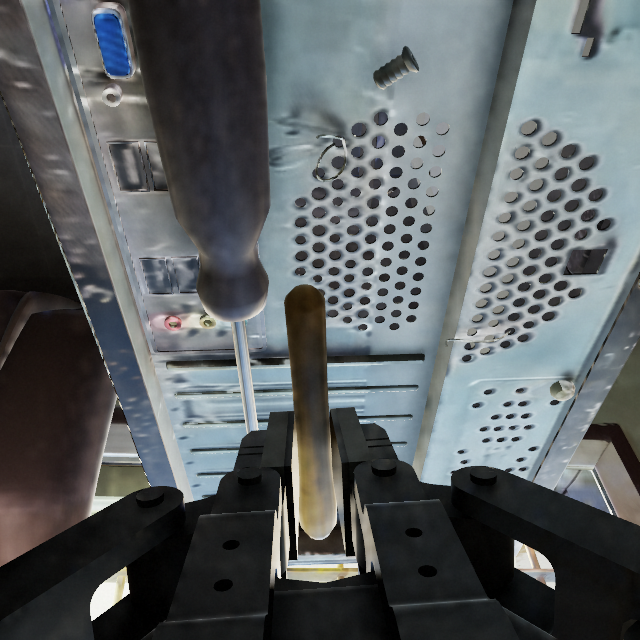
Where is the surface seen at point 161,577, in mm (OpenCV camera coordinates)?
(-29, 46, 103)

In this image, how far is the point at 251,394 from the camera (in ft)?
0.68

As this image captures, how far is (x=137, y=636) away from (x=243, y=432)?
153mm

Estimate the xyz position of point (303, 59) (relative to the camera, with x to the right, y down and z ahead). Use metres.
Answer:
(-0.004, -0.065, 0.143)

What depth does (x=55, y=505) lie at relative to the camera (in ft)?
1.63

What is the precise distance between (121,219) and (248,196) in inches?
2.07

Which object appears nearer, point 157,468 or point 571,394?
point 571,394

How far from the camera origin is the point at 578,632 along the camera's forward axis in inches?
3.50

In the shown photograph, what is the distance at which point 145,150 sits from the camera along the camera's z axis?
157mm

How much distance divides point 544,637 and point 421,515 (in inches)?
0.90

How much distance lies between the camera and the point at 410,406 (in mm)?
245

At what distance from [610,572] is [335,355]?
0.472 feet

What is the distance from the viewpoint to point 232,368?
219mm

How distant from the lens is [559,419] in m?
0.23

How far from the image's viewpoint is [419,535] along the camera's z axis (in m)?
0.08

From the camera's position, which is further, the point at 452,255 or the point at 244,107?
the point at 452,255

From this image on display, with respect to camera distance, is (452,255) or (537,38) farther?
(452,255)
